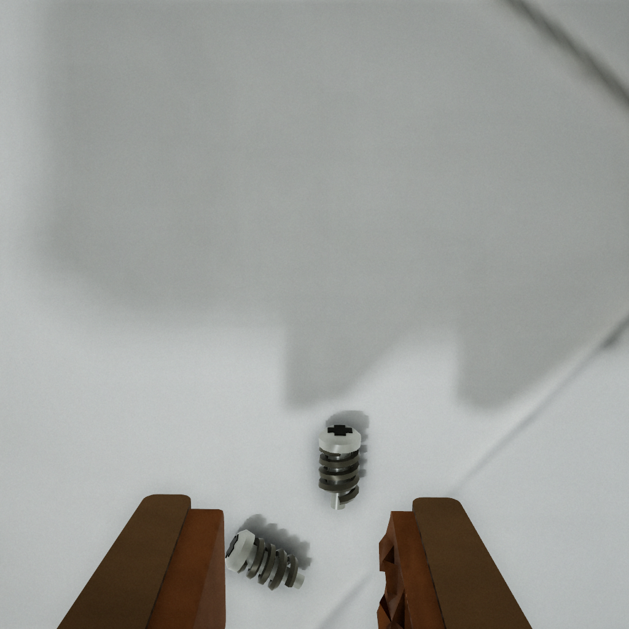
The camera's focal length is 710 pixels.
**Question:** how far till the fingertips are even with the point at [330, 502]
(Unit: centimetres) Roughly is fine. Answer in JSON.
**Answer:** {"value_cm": 3}

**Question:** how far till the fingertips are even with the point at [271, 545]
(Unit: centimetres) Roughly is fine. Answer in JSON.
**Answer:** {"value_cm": 3}

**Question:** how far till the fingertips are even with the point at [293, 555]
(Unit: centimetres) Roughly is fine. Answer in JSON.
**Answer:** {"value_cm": 3}

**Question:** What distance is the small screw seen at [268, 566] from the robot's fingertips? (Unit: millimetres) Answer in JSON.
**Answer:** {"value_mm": 30}

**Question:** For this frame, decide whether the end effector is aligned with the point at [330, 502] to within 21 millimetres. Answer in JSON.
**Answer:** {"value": true}

